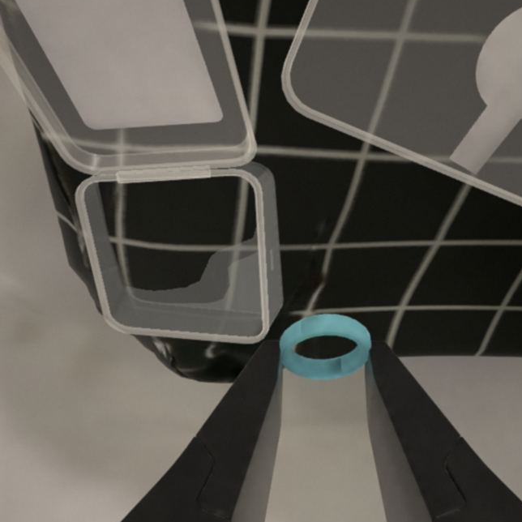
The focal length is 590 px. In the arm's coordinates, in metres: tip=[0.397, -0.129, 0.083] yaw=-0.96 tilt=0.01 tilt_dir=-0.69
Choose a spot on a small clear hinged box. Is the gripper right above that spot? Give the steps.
Small clear hinged box: at (96, 66)
Where the gripper would land: (324, 183)
Offset right in the image ≈ -0.055 m
Offset up in the image ≈ 0.045 m
Image right, in the arm's axes = (cos(yaw), sin(yaw)) = (cos(-0.96), sin(-0.96)) = (0.574, -0.819)
Image up, in the arm's axes = (-sin(yaw), cos(yaw)) = (0.819, 0.574)
Move = offset right × image right + offset up × image up = -0.055 × (0.574, -0.819) + 0.045 × (0.819, 0.574) = (0.005, 0.071) m
New position = tip + move = (0.397, -0.129) + (0.005, 0.071) = (0.402, -0.058) m
Distance to move = √(0.005² + 0.071²) = 0.071 m
Lined up (within 0.02 m)? 0.071 ≥ 0.02, so no
